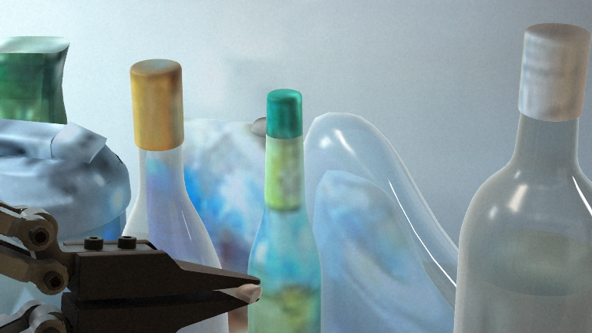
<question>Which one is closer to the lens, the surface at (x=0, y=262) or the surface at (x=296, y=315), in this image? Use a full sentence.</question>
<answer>Between the surface at (x=0, y=262) and the surface at (x=296, y=315), the one that comes first in depth is the surface at (x=0, y=262).</answer>
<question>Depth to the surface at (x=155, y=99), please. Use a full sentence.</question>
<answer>The estimated depth of the surface at (x=155, y=99) from the camera is 56.8 centimeters.</answer>
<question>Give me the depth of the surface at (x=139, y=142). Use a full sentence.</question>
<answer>The picture puts the surface at (x=139, y=142) at a depth of 58.3 centimeters.</answer>
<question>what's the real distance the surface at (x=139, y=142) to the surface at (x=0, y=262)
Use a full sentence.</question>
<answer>The surface at (x=139, y=142) and the surface at (x=0, y=262) are 31.0 centimeters apart.</answer>
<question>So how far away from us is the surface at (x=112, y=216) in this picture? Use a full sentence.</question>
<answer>The surface at (x=112, y=216) appears at a camera distance of 63.3 centimeters.</answer>
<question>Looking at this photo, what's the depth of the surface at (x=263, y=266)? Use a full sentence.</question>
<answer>Relative to the camera, the surface at (x=263, y=266) sits at a depth of 64.7 centimeters.</answer>
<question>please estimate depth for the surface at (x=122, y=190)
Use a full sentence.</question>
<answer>The surface at (x=122, y=190) has a depth from the camera of 64.1 centimeters.</answer>
